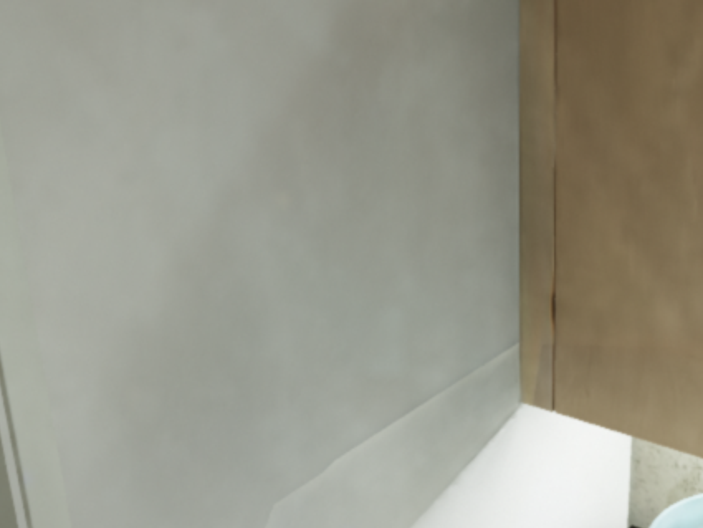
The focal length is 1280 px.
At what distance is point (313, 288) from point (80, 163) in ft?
1.03

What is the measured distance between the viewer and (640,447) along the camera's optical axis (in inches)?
74.41

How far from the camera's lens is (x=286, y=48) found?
1162 mm

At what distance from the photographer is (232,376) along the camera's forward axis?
47.08 inches

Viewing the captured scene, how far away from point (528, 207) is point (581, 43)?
211 millimetres

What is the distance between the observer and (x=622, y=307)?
146.3cm

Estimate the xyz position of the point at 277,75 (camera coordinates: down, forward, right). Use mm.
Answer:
(-167, 1159, -65)

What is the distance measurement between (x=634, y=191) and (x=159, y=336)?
1.886ft

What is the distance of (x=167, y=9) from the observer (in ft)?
3.44

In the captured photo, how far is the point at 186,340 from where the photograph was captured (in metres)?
1.14

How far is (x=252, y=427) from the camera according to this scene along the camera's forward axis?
123.2 cm

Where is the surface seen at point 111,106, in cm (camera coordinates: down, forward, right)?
(-12.2, 102.7, -18.6)

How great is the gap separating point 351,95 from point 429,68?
0.12m

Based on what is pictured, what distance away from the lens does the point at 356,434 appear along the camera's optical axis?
136.2 cm

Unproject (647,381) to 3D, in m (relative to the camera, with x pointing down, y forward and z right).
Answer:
(0.137, 1.473, 0.345)

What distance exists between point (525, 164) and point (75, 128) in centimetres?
63.6

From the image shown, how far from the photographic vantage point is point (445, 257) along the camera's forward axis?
1.42m

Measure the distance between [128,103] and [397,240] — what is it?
0.39 meters
